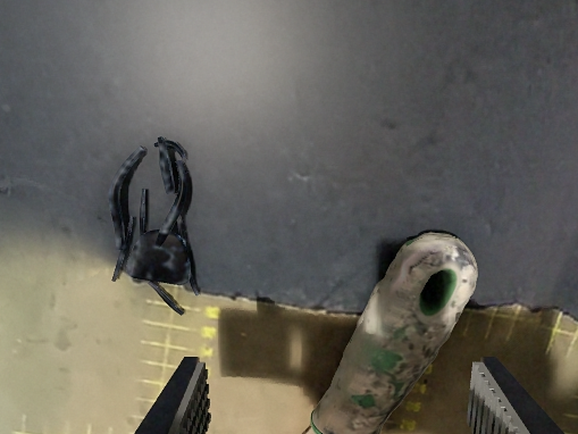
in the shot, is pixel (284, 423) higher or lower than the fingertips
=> Lower.
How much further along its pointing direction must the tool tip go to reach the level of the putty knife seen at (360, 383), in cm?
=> Approx. 4.8 cm.
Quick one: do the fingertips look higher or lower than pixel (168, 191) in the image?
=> Lower.
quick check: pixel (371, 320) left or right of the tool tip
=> Right.
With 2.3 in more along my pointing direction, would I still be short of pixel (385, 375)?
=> Nope.
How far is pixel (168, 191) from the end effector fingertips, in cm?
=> Approx. 10.7 cm.
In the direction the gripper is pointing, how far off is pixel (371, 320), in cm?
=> Approx. 5.0 cm.
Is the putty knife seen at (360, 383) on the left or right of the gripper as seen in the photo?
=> Right.
